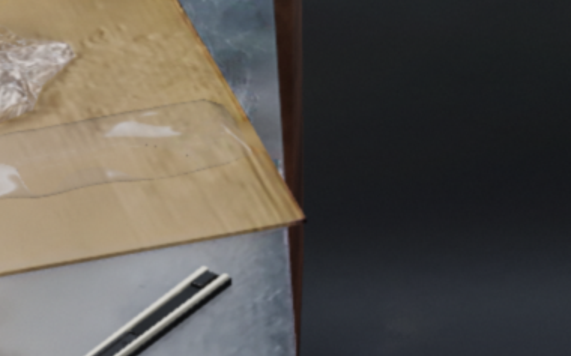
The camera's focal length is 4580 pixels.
(1) How far from the camera would you say the clear plastic bag at [146, 146] is, in metres? Round it.
Solution: 2.7 meters
(2) Identify the one closer to the camera: the point at [296, 83] or the point at [59, 208].
Solution: The point at [59, 208]
(3) Estimate the camera's range to the point at [23, 244]. Measure in metres. Round it.
Solution: 2.7 meters
(4) Find the distance between the point at [163, 203] and the camera. Measure in metres. Round it.
Solution: 2.7 meters
(5) Depth estimate for the point at [119, 45], please. Measure in metres. Round it.
Solution: 2.9 meters
